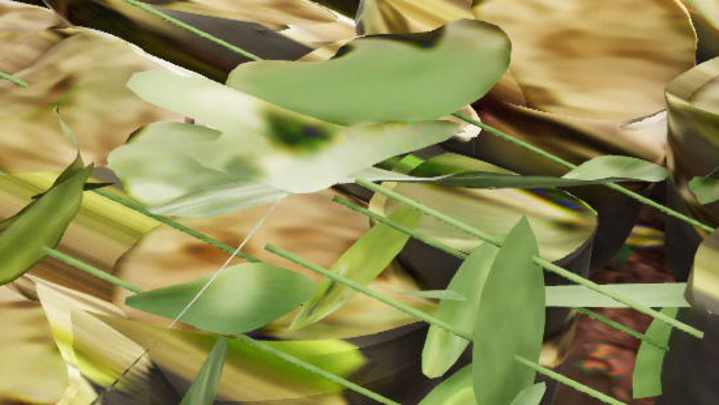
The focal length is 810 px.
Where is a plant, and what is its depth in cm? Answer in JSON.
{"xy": [218, 165], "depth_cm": 23.2}
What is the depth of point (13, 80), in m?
0.40
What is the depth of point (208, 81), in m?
0.22
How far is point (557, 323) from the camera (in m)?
0.35
